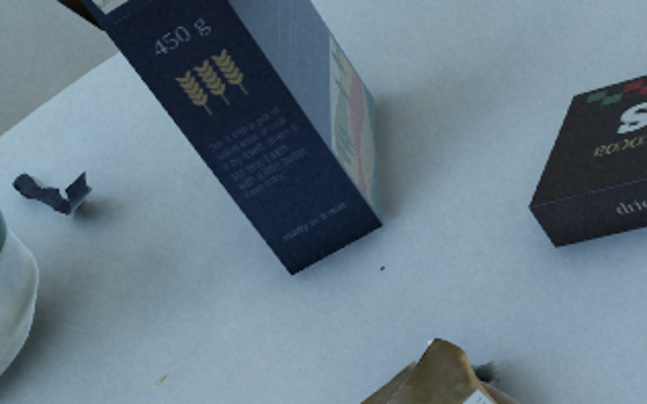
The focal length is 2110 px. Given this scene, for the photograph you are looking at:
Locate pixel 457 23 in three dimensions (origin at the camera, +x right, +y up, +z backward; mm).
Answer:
(58, 77, -921)

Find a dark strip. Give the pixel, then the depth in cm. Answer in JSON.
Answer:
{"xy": [27, 187], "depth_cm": 104.4}

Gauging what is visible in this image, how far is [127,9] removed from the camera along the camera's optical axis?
2.524 ft

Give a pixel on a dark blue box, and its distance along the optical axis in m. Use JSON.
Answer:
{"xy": [226, 85], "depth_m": 0.787}

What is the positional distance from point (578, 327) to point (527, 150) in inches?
4.89

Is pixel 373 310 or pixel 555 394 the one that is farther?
pixel 373 310

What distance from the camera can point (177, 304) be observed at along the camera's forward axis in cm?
86.8

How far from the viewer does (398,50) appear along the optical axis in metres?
0.934

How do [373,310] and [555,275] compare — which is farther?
[373,310]

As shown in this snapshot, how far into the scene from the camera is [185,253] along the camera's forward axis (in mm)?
900

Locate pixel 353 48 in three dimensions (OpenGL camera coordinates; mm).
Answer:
(14, 70, -963)

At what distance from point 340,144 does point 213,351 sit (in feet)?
0.309

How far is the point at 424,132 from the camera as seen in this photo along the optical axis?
861 mm

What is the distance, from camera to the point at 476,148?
82.6cm

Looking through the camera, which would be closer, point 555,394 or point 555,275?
point 555,394

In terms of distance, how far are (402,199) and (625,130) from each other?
123 millimetres

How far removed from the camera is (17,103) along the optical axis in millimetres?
1561

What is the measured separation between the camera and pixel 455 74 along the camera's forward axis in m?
0.885

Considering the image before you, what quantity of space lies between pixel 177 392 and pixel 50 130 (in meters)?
0.319
